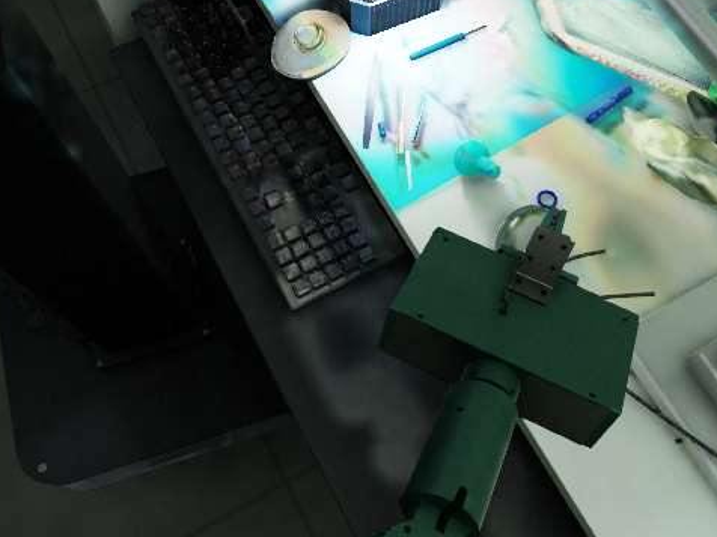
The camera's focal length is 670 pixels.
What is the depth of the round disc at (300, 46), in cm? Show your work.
Real span ~ 8.5 cm
Endpoints: (271, 46), (349, 46)
Span in pixels = 349 - 271 = 78 px
Distance = focal length * real span / span in pixels = 670 * 8.5 / 78 = 73.0 cm
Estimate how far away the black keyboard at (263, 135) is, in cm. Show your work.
Real span ~ 16.1 cm
Endpoints: (212, 163), (317, 106)
Span in pixels = sqrt((317 - 212)**2 + (163 - 106)**2) = 119 px
Distance = focal length * real span / span in pixels = 670 * 16.1 / 119 = 90.6 cm
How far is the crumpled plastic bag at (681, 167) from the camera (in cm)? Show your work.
Real span ~ 5.6 cm
Endpoints: (672, 186), (697, 136)
Span in pixels = sqrt((697 - 672)**2 + (186 - 136)**2) = 56 px
Distance = focal length * real span / span in pixels = 670 * 5.6 / 56 = 67.0 cm
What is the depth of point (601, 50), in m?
0.75
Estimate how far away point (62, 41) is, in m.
1.69
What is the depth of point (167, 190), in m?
1.12
